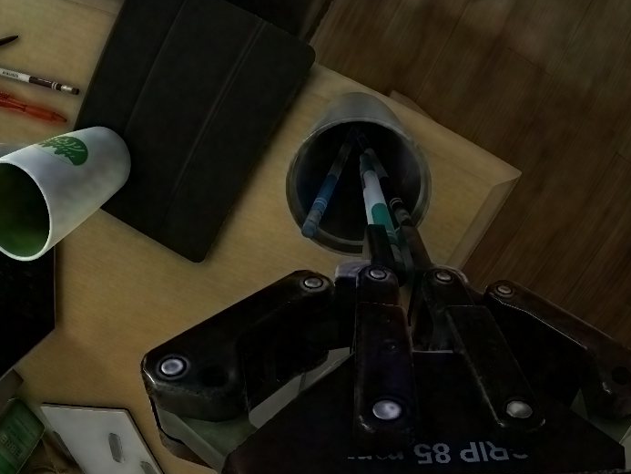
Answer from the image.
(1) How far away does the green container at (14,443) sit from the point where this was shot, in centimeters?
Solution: 56.6 centimeters
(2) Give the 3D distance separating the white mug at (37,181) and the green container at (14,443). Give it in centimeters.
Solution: 55.6 centimeters
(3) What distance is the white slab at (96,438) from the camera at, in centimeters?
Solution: 62.3 centimeters
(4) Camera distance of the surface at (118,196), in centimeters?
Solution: 44.5 centimeters
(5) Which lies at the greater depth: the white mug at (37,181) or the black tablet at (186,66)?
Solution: The black tablet
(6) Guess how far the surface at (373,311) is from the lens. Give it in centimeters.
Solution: 10.2 centimeters
